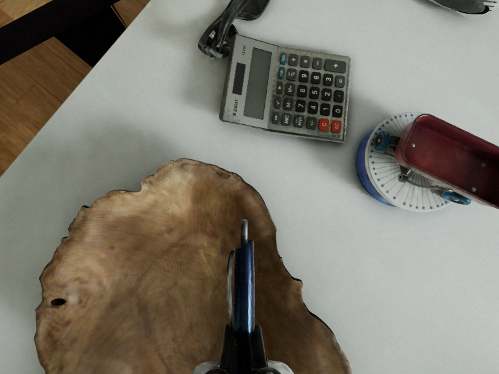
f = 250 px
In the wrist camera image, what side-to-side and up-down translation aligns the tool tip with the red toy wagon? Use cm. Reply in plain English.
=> Needs 17.5 cm to the right and 11.4 cm up to point at the red toy wagon.
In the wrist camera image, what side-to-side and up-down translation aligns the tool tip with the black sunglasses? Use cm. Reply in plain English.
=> Needs 1.6 cm to the right and 30.9 cm up to point at the black sunglasses.
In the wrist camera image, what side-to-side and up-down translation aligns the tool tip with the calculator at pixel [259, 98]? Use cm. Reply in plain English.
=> Needs 1.8 cm to the right and 18.2 cm up to point at the calculator.
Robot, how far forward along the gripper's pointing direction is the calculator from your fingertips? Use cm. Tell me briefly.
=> About 11.5 cm along the axis.
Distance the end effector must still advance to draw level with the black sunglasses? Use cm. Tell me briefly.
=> Estimated 13.3 cm.
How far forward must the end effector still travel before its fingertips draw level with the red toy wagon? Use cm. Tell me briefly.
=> Roughly 7.2 cm ahead of the tips.
